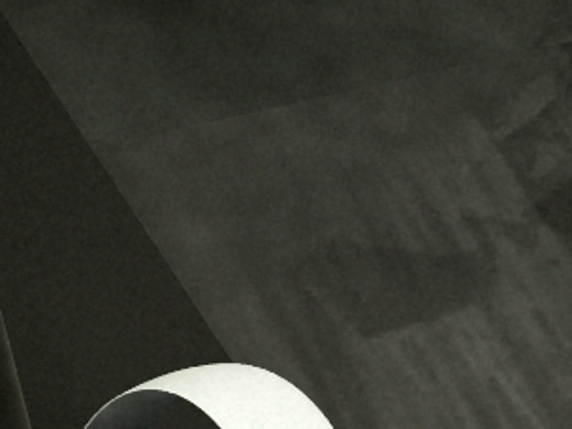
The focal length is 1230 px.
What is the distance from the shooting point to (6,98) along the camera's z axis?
23.36 inches

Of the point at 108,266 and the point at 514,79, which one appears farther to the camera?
the point at 514,79

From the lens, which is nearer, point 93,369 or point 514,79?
point 93,369

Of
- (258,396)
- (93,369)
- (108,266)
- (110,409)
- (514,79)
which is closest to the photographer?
(258,396)

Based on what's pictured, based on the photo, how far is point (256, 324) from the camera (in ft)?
4.568

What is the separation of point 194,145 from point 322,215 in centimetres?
19.3

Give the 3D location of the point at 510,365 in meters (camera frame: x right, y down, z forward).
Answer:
(0.253, 0.171, 1.373)

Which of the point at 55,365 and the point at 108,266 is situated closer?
the point at 55,365

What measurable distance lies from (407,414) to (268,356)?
0.167m

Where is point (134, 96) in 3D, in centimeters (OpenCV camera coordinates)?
(-19.5, -15.2, 161.9)

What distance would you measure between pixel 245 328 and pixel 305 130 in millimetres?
324

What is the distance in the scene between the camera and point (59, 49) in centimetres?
166.8

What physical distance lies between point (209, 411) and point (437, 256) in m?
1.196

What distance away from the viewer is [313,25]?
173.4cm

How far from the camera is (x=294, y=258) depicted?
145.8 centimetres

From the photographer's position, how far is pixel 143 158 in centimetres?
154.8

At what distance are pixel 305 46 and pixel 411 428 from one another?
61.4 centimetres

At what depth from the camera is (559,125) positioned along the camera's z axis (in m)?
1.634

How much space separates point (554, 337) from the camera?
1.403 meters

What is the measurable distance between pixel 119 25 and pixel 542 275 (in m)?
0.674

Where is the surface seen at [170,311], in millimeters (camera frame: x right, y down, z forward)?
(-48, 40, 514)

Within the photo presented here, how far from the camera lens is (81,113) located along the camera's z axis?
159.3 cm

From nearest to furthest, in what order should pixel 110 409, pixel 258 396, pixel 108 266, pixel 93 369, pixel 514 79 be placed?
pixel 258 396 → pixel 110 409 → pixel 93 369 → pixel 108 266 → pixel 514 79
